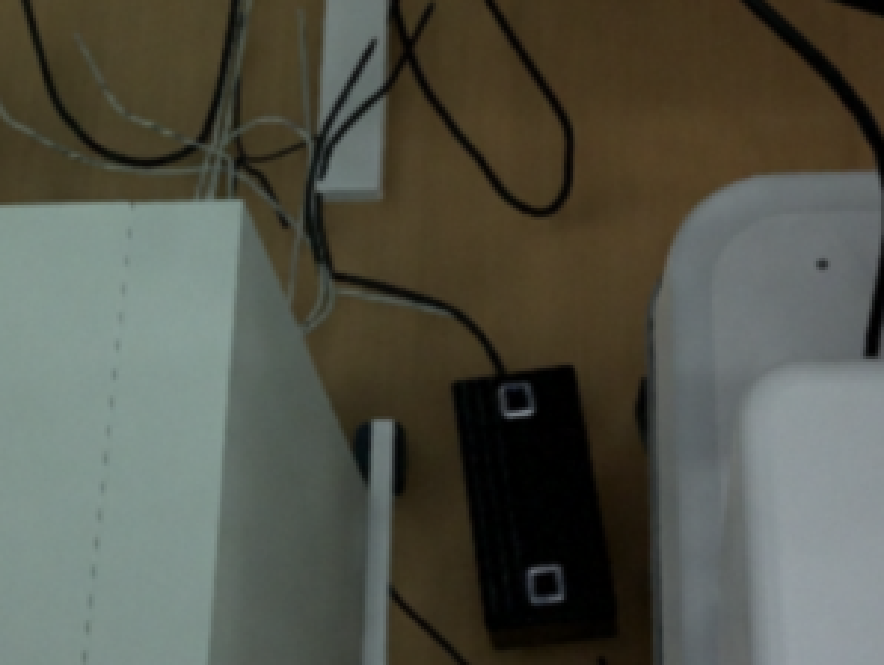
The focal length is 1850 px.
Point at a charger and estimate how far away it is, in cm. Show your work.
Location: (544, 467)
Endpoints: (516, 371), (554, 643)
Size in pixels = √((554 - 516)² + (643 - 371)²) = 275 px
True size ≈ 22.2 cm
Depth = focal length × true size / size in pixels = 1850 × 22.2 / 275 = 149.3 cm
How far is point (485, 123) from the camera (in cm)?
173.7
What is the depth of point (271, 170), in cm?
176.7
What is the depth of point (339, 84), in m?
1.749
